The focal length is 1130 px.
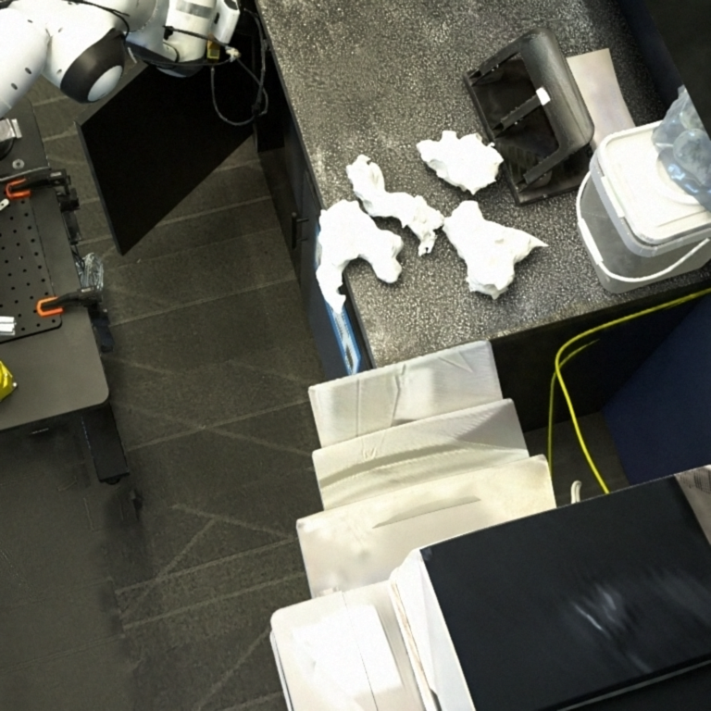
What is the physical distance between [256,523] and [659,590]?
135.4 centimetres

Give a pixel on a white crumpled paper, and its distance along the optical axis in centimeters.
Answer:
[445,156], 186.3 centimeters

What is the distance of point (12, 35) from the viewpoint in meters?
1.520

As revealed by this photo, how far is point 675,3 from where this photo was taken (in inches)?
47.65

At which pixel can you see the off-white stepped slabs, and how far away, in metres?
(391,394), 1.748 metres

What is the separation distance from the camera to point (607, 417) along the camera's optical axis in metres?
2.697

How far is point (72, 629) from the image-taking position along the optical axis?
249.1 centimetres

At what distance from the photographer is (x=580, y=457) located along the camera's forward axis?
8.808ft

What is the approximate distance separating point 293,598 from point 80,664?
19.14 inches

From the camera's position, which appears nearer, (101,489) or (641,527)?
(641,527)

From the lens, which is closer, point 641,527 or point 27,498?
point 641,527

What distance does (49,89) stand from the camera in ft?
9.585

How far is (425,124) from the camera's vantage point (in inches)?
77.30

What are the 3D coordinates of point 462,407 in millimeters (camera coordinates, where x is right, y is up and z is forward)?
(168, -82, 1771)

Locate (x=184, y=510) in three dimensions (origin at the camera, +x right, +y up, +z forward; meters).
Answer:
(-0.391, -0.355, 2.589)

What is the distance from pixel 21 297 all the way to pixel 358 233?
1.888 ft

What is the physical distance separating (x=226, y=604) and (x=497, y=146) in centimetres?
121.2

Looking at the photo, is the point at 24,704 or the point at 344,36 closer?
the point at 344,36

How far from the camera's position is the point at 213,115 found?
2564 millimetres
